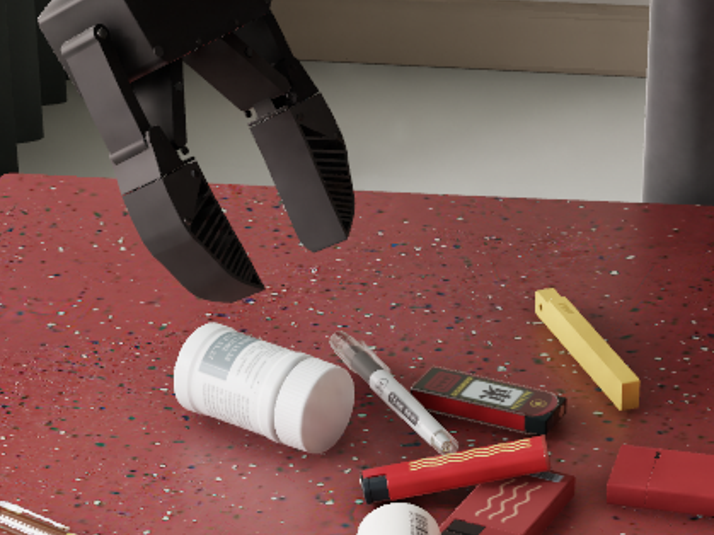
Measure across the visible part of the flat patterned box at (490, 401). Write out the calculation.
Physical span ~ 6.8 cm
Edges: (414, 384), (562, 418)
Apparent span = sqrt((562 - 414)**2 + (418 - 384)**2) = 152 px
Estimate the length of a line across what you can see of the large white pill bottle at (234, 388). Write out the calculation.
Physical span ~ 3.9 cm
Edges: (224, 420), (252, 337)
Apparent span = sqrt((252 - 224)**2 + (420 - 337)**2) = 88 px
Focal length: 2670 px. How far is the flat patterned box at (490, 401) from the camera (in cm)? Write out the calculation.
Depth = focal length * physical span / apparent span = 2670 * 6.8 / 152 = 119.4 cm
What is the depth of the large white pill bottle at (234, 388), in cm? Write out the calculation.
Depth = focal length * physical span / apparent span = 2670 * 3.9 / 88 = 118.3 cm
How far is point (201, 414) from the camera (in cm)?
120.2
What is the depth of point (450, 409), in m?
1.19
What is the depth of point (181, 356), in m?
1.18
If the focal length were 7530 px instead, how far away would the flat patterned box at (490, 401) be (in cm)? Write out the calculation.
Depth = focal length * physical span / apparent span = 7530 * 6.8 / 152 = 336.9 cm
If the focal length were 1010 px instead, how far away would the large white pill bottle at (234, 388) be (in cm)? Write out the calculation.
Depth = focal length * physical span / apparent span = 1010 * 3.9 / 88 = 44.8 cm
